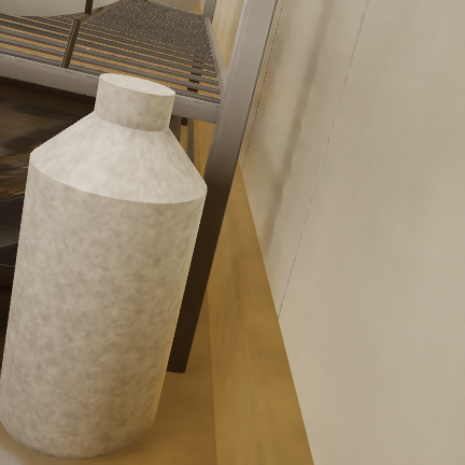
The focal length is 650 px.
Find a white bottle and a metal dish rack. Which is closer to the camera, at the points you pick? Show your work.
White bottle: pixel (127, 271), depth ~ 20.5 cm
Metal dish rack: pixel (56, 74), depth ~ 24.4 cm
Compare the depths: 20.5 < 24.4
Closer: white bottle
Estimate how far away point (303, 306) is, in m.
0.226
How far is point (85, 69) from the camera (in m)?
0.275
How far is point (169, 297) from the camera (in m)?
0.223
